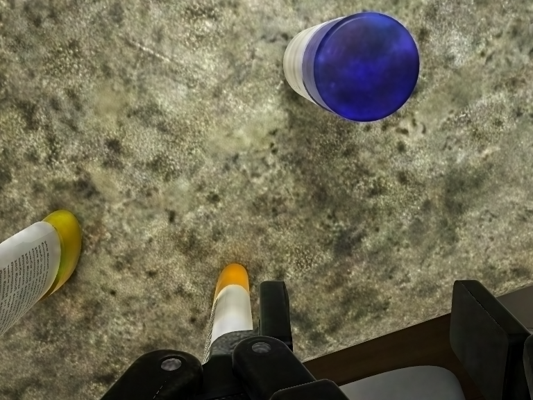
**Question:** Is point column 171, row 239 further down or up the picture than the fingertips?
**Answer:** up

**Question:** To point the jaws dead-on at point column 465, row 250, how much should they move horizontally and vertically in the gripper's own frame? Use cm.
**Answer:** 9.0 cm right, then 3.9 cm down

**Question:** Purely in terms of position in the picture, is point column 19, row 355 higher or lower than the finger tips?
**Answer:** lower

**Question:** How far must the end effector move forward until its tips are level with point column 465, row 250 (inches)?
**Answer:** around 6.2 in

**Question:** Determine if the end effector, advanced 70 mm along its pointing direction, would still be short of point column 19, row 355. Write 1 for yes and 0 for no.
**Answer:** 1

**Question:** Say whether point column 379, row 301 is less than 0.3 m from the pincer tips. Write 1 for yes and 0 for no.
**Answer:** 1

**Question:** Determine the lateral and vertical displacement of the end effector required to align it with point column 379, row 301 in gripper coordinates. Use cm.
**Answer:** 4.1 cm right, then 7.1 cm down

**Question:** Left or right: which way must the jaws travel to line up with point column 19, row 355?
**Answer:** left

